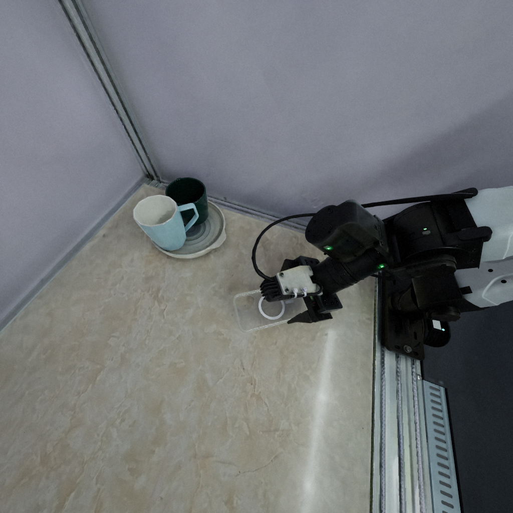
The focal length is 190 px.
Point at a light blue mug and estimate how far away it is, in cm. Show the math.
Pixel: (157, 219)
Opposite edges: (151, 238), (173, 199)
Size in the image = √((173 - 151)² + (238 - 199)²) = 45 px
Actual size ≈ 9.2 cm
Distance = focal length · actual size / size in the image = 190 · 9.2 / 45 = 38.8 cm
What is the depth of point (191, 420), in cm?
31.3
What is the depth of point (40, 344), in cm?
34.9
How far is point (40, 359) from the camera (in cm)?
33.8
